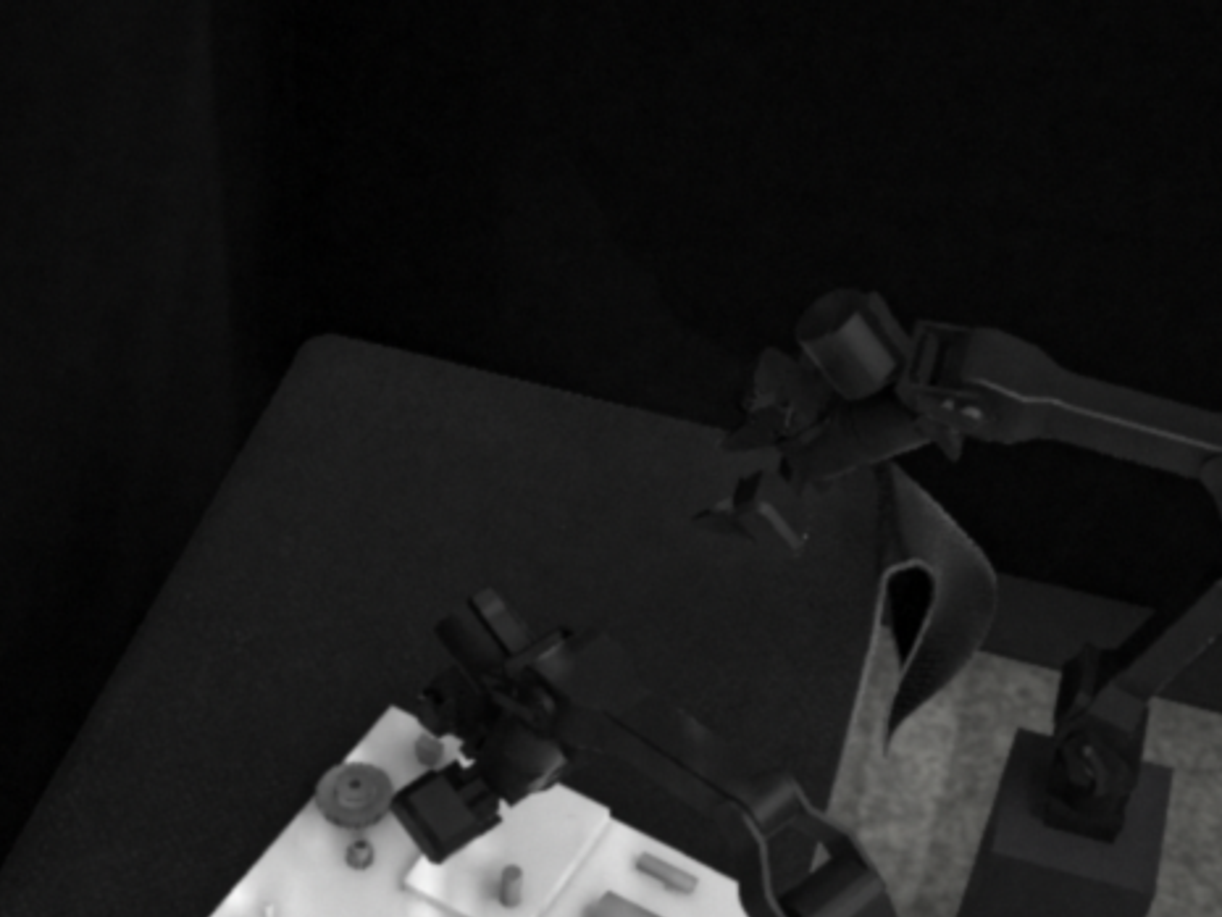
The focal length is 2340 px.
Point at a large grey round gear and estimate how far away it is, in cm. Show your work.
Location: (345, 784)
Endpoints: (354, 761), (354, 829)
Size in the image = 829 - 761 = 68 px
Physical size ≈ 5.8 cm
Depth = focal length · physical size / size in the image = 2340 · 5.8 / 68 = 199.6 cm
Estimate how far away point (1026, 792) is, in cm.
201.0
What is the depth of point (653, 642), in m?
2.079
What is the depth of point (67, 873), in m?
1.850
